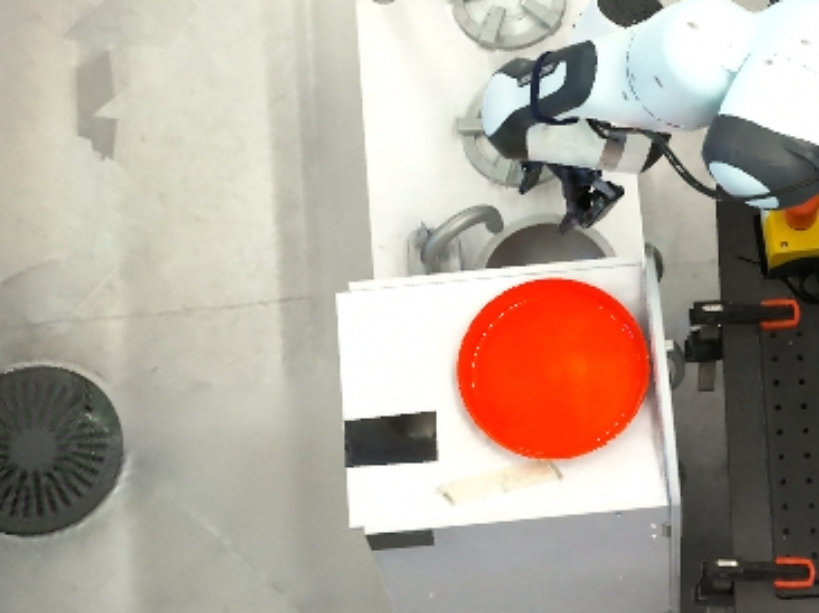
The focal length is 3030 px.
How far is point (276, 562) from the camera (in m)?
3.686
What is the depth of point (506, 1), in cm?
346.2
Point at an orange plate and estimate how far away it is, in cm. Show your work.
Location: (513, 379)
Endpoints: (456, 369), (648, 369)
Size in pixels = 648 − 456 = 192 px
True size ≈ 18.3 cm
Distance = focal length × true size ÷ size in pixels = 3030 × 18.3 ÷ 192 = 288.8 cm
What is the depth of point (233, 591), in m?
3.674
